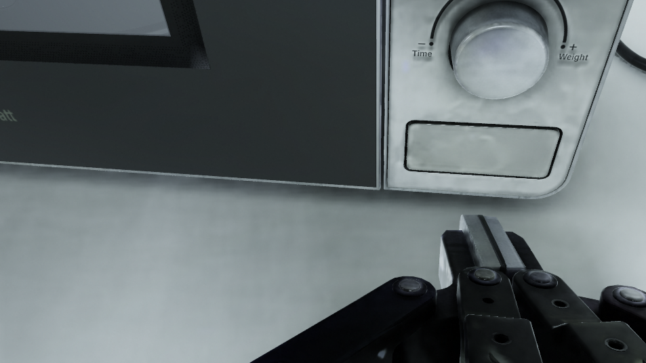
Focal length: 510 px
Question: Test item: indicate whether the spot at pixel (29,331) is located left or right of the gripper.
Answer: left

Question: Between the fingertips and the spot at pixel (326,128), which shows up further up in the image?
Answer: the spot at pixel (326,128)

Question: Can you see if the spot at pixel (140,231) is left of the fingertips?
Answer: yes

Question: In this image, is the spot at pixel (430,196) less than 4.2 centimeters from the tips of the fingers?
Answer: no

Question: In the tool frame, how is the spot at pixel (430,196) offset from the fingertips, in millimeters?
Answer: left: 5 millimeters; down: 12 millimeters; forward: 76 millimeters

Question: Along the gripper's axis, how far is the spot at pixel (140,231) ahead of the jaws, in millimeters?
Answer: roughly 56 millimeters

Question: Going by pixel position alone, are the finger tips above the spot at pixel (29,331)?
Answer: yes

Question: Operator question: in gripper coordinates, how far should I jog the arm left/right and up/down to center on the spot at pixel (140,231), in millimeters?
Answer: left: 138 millimeters; down: 24 millimeters

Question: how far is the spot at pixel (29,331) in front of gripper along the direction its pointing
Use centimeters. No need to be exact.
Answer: roughly 1 centimeter

